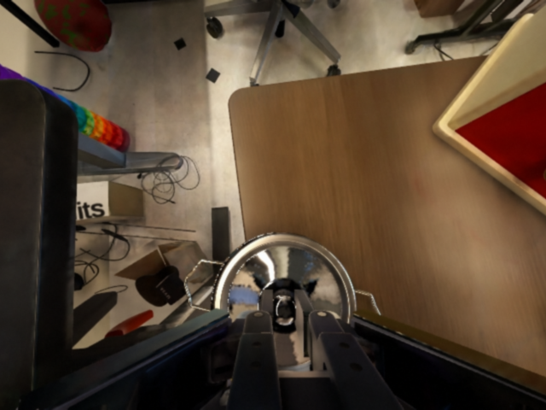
The distance between the camera and the spot at pixel (444, 162) comes out to 0.181m.
Seen from the camera, the spot at pixel (539, 188) lies at a depth of 0.164m.
Between the spot at pixel (406, 364) and the silver pot at (220, 263), the one that comes first in depth is the spot at pixel (406, 364).
The spot at pixel (424, 182) appears at a camera distance of 0.179m.
Of the spot at pixel (372, 291) and the spot at pixel (16, 306), the shallower in depth is the spot at pixel (16, 306).
